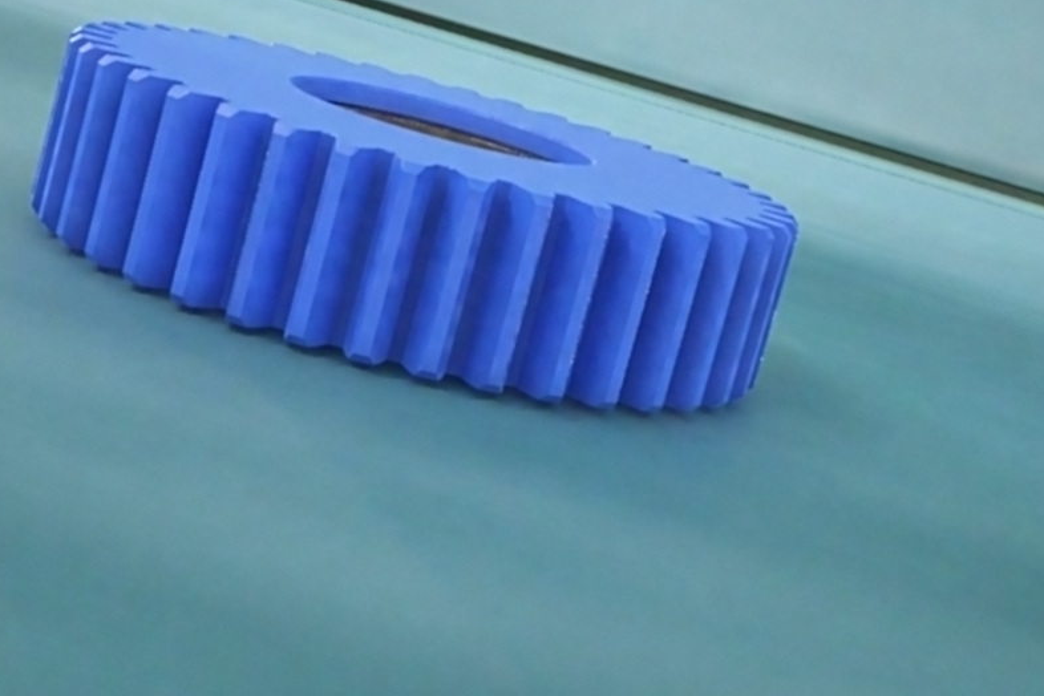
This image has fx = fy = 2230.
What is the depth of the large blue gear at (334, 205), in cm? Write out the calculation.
Actual size ≈ 7.9 cm
Opposite edges: (46, 133), (774, 315)
Size in the image = √((774 - 46)² + (315 - 133)²) = 750 px
Distance = focal length × actual size / size in the image = 2230 × 7.9 / 750 = 23.5 cm
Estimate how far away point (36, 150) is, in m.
0.281
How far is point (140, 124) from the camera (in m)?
0.222
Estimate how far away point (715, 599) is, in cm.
17.3
